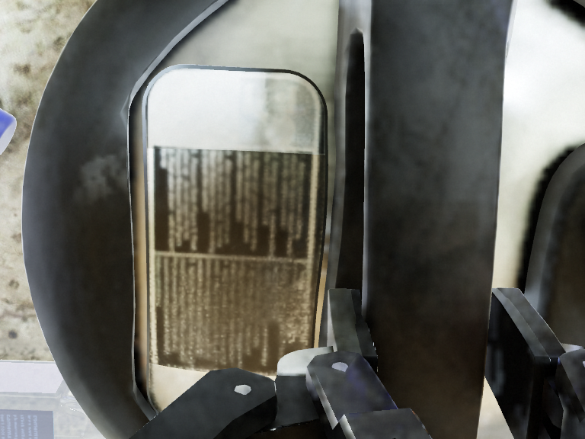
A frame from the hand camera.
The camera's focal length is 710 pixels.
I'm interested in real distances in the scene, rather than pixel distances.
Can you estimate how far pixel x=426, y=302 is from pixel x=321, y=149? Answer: Approximately 0.061 m
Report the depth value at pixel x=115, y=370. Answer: Approximately 0.210 m
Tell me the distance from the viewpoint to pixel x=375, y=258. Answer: Approximately 0.145 m
